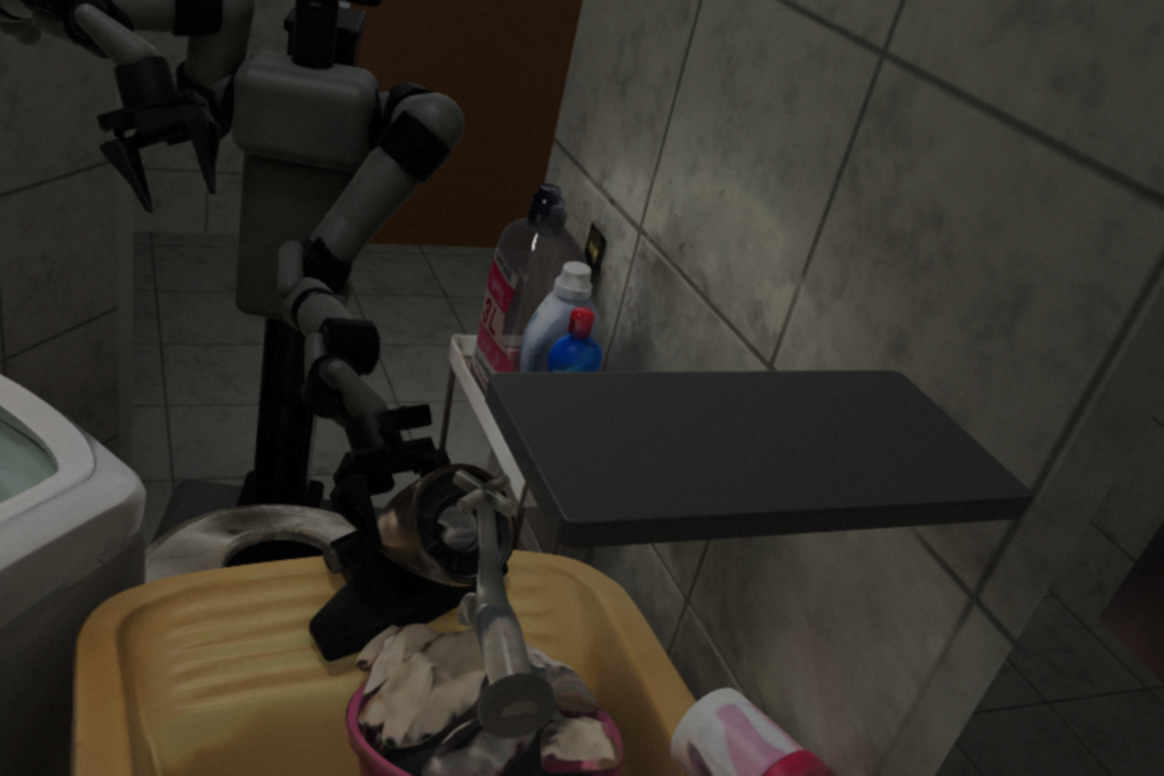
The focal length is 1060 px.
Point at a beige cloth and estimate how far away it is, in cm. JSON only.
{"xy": [414, 681], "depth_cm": 101.5}
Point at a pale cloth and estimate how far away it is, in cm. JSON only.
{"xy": [575, 748], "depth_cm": 97.2}
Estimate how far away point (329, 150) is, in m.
1.528
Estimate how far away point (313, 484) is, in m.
2.169
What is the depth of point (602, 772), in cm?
95.8
